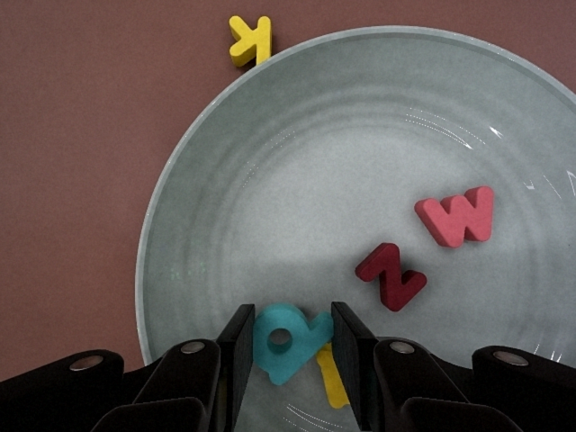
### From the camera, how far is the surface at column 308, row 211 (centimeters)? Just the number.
11.1

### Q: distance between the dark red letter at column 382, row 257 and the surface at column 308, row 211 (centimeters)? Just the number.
4.0

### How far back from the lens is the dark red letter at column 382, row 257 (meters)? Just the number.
0.101

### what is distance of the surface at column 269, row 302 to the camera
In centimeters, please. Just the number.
10.8

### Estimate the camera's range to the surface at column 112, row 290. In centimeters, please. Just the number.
12.3

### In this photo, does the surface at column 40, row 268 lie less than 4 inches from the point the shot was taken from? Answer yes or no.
no

